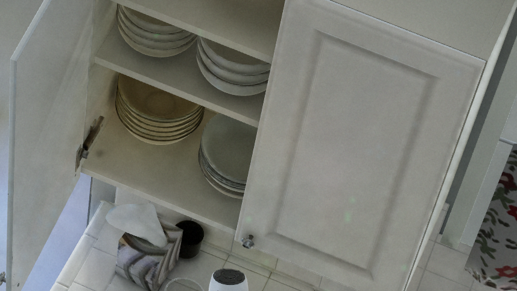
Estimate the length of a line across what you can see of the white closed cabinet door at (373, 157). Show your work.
Physical size ≈ 36.9 cm
Edge pixels: (260, 116), (442, 182)
Apparent size = sqrt((442 - 260)^2 + (182 - 116)^2) = 194 px
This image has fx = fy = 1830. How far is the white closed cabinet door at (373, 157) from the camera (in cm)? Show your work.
Depth = focal length * physical size / apparent size = 1830 * 36.9 / 194 = 348.1 cm
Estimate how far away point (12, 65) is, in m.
3.068
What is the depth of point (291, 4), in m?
3.233
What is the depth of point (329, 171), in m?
3.542
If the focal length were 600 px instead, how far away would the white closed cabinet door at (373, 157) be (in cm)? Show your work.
Depth = focal length * physical size / apparent size = 600 * 36.9 / 194 = 114.1 cm
